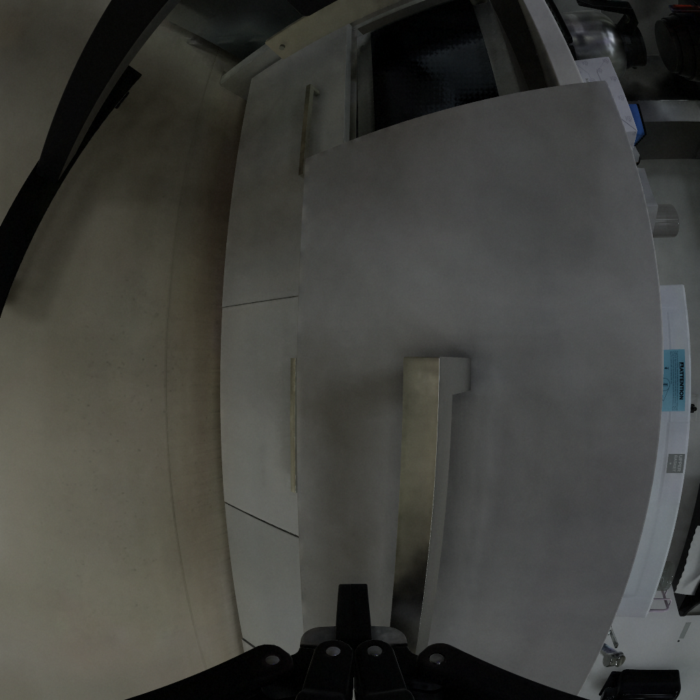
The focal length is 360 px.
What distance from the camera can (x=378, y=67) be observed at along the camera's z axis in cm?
53.7

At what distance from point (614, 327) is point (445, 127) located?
0.347ft

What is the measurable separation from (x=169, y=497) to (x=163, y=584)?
0.813 ft

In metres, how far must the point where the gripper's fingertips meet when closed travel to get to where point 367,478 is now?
0.055

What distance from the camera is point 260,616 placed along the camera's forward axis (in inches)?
27.44

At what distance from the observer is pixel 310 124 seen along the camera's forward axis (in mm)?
608

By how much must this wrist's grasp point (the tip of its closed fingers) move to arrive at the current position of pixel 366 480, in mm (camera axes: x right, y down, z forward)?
(6, -49, 23)

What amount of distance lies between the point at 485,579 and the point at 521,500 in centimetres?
3.8

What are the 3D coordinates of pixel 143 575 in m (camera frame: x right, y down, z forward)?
(-0.500, 0.546, 0.646)

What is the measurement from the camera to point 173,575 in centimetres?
71.5

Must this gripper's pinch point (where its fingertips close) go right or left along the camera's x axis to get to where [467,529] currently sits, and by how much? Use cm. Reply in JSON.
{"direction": "right", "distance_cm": 4.4}

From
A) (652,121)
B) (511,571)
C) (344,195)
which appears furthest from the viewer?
(652,121)

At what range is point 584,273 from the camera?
0.101 meters

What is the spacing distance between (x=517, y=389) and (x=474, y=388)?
0.052 ft

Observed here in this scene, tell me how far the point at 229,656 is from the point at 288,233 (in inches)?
48.75

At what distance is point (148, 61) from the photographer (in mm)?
618

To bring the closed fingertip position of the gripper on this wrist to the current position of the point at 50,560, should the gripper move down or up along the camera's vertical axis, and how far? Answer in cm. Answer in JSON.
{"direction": "down", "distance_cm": 33.7}

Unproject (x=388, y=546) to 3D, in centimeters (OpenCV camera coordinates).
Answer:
(1.7, 8.6, 14.1)

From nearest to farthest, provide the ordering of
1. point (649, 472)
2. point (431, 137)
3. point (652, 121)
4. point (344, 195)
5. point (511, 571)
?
point (649, 472) → point (511, 571) → point (431, 137) → point (344, 195) → point (652, 121)

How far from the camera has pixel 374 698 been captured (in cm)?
5.8

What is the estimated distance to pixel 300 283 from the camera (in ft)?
0.576

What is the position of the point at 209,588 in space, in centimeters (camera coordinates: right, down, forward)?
(-39.2, 66.7, 79.4)

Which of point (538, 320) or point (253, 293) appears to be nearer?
point (538, 320)

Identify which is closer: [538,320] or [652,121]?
[538,320]

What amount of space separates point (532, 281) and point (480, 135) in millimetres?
65

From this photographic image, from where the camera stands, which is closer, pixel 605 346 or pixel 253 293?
pixel 605 346

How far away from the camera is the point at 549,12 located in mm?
325
